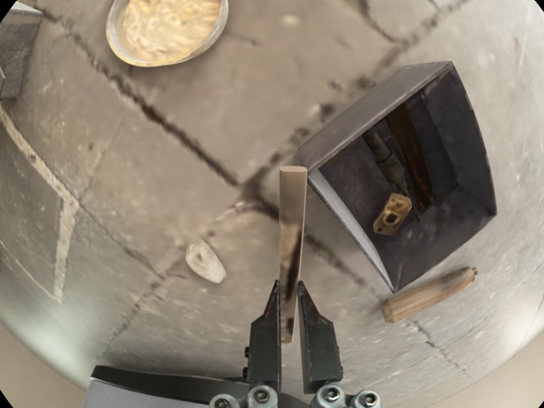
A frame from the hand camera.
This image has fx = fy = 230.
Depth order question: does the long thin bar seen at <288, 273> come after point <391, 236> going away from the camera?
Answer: no
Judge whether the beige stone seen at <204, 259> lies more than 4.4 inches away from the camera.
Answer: yes
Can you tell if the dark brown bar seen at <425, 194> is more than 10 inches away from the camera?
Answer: no
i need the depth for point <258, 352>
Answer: roughly 2.9 inches
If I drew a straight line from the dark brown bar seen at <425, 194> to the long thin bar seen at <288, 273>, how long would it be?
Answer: roughly 5.6 inches
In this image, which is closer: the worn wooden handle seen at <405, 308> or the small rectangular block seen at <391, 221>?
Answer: the small rectangular block
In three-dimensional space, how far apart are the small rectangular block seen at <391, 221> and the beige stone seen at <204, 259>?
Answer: roughly 6.7 inches
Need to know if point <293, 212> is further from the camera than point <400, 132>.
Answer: no
